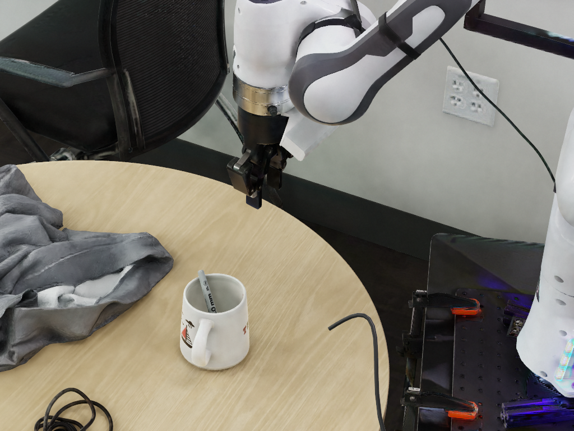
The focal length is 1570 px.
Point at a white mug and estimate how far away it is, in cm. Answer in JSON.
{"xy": [198, 347], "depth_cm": 213.6}
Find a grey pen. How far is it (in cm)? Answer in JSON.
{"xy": [209, 306], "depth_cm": 220.8}
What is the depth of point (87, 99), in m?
3.17
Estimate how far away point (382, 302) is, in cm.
349.2
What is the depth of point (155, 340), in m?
2.26
